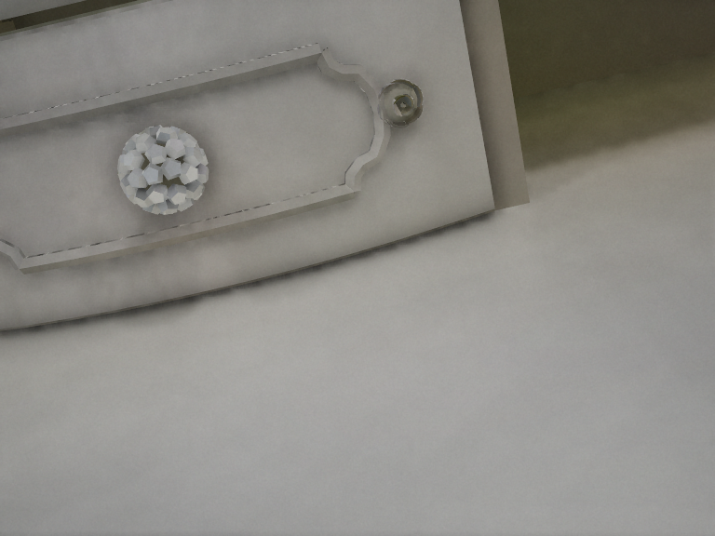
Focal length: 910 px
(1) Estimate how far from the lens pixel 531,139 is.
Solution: 12.6 inches
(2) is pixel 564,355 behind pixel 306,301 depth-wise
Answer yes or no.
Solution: no
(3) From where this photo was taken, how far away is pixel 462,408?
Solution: 6.7 inches
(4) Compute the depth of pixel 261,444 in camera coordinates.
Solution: 6.9 inches
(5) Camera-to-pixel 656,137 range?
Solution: 11.4 inches
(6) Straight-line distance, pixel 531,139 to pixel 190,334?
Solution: 5.9 inches
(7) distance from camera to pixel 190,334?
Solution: 9.0 inches
